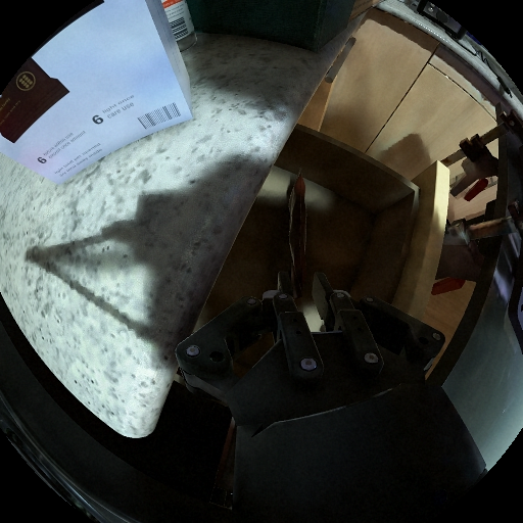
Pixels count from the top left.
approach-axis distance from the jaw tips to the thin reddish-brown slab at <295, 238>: 3.4 cm
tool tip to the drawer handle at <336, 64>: 31.0 cm
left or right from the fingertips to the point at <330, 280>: Right
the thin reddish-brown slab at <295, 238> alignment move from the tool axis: Left 0.0 cm, up 2.7 cm
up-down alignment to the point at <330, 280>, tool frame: Down 2.5 cm
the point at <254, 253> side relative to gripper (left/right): Left
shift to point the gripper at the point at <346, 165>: Right 5.1 cm, up 9.8 cm
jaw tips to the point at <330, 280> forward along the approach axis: 5.4 cm
